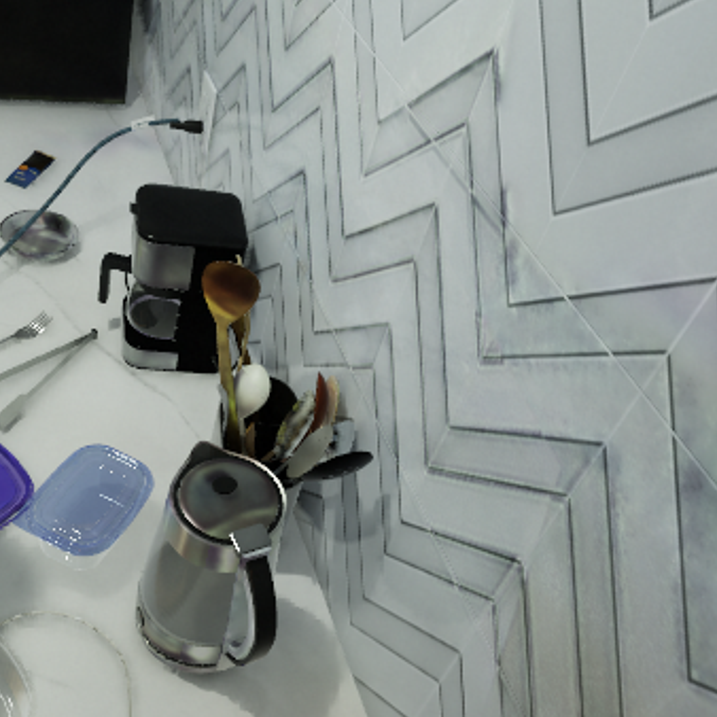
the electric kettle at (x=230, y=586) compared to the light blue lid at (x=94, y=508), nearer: the electric kettle
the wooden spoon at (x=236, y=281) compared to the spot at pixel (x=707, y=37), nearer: the spot at pixel (x=707, y=37)
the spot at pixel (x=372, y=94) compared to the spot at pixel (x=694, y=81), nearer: the spot at pixel (x=694, y=81)
